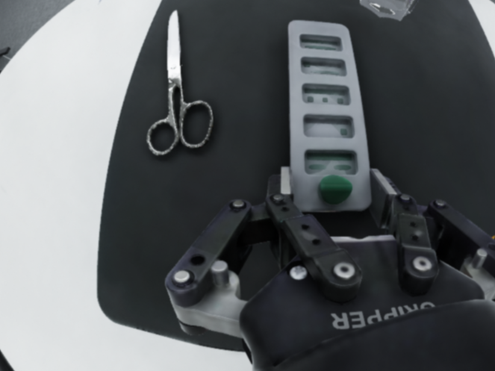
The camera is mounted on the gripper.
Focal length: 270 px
How far to the side of the end effector does the scissors lie? Report lengths in cm.
left by 12.8 centimetres
vertical offset, wrist-cam image, gripper line to the scissors
Report lengths in cm.
up by 11.2 centimetres
What forward advance puts the fingertips level with the scissors? Report lengths in cm.
around 8.6 centimetres
